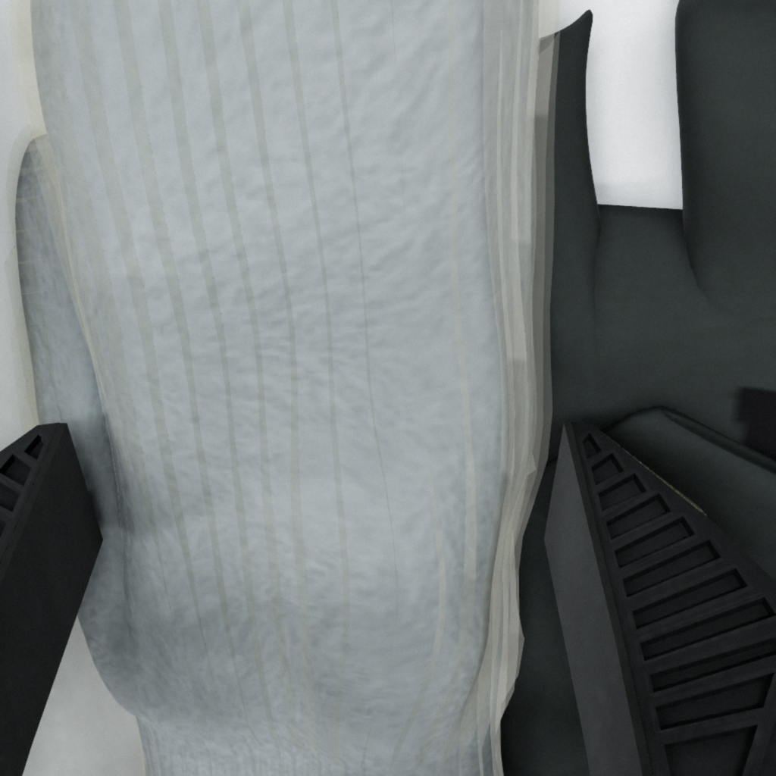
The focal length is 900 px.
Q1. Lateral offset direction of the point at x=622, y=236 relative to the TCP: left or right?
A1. Right for the point at x=622, y=236.

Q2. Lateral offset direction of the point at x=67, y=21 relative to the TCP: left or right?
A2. Left for the point at x=67, y=21.

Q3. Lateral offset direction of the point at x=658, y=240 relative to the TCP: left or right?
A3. Right for the point at x=658, y=240.

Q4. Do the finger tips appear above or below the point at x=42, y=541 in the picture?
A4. The finger tips appear above the point at x=42, y=541 in the picture.

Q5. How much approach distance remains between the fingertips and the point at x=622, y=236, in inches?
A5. About 0.3 inches along the axis.

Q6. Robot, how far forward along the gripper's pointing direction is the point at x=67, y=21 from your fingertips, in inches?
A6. It's 0.5 inches.

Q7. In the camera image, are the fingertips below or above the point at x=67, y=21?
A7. In the camera image, the fingertips are below the point at x=67, y=21.

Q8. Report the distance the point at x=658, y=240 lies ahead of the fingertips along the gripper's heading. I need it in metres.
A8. Roughly 0.006 metres ahead of the tips.

